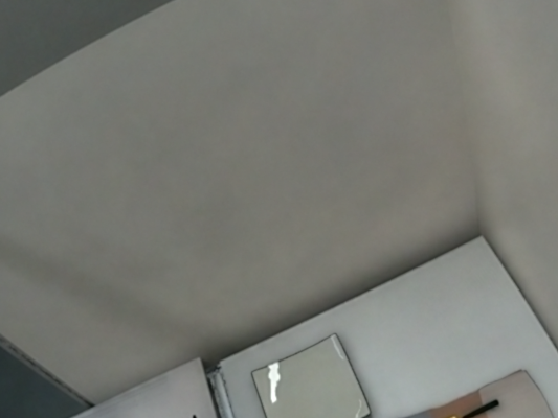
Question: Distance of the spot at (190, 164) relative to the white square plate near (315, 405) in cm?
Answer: 59.4 centimetres

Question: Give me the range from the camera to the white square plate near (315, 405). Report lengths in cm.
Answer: 125.5 centimetres

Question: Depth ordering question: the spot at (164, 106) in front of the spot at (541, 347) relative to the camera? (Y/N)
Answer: Y

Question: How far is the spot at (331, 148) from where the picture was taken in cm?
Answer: 111.1 centimetres

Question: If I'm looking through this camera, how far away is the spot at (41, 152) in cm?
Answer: 92.0 centimetres

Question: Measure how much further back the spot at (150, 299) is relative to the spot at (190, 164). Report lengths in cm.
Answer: 19.6 centimetres

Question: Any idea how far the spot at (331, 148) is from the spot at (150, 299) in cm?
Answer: 48.5 centimetres

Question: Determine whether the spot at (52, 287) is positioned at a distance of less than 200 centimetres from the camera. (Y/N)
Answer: Y

